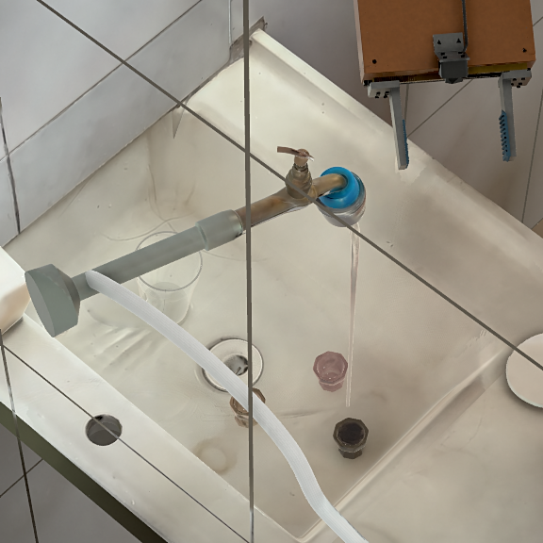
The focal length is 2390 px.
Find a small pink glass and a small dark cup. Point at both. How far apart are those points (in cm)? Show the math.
Small pink glass: at (330, 363), depth ≈ 242.8 cm
Small dark cup: at (344, 431), depth ≈ 237.1 cm
Offset in the image plane ≈ 6.7 cm
Depth offset = 242.8 - 237.1 = 5.7 cm
Total distance = √(offset in the image plane² + depth offset²) = √(6.7² + 5.7²) = 8.8 cm
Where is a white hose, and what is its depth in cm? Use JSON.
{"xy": [115, 293], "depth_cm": 197.0}
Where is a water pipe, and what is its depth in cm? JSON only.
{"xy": [191, 238], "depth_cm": 202.8}
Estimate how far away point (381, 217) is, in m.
2.429
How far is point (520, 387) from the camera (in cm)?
231.1
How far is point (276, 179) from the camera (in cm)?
246.0
